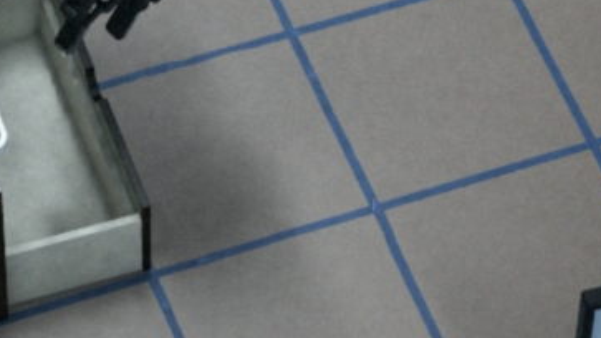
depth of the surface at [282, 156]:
14 feet.
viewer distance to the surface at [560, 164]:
14 feet.
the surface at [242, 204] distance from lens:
14 feet.
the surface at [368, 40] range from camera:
15 feet.
